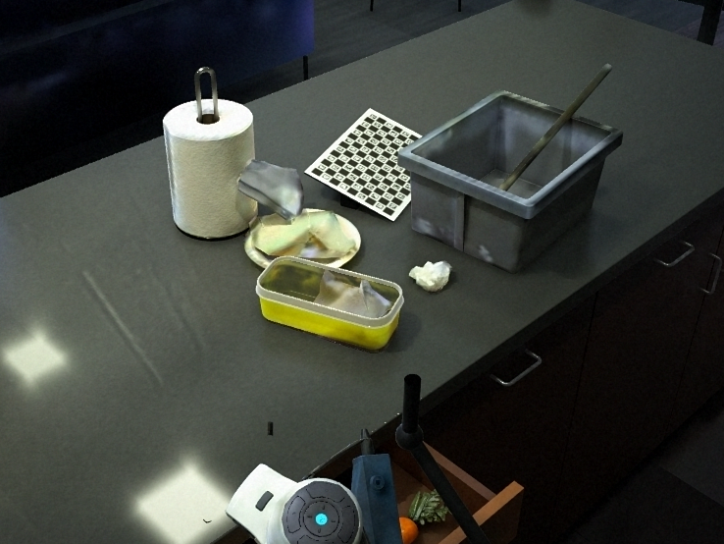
Q1. Compare the spot at (x=322, y=512) with the calibration board at (x=362, y=181): which one is closer to the camera?
A1. the spot at (x=322, y=512)

Q2. I need to know: is the crumpled tissue at (x=435, y=276) over 8 feet from the camera?
A2. no

Q3. Determine whether the paper towel roll at (x=225, y=166) is positioned farther from the camera than the spot at (x=709, y=225).
A3. no

Q4. Using depth, how far is the yellow box at (x=291, y=314) from the paper towel roll at (x=225, y=166), in feet?
A4. ~1.0 feet

Q5. Is the separation between the yellow box at (x=291, y=314) and the camera under 3 feet?
A5. no

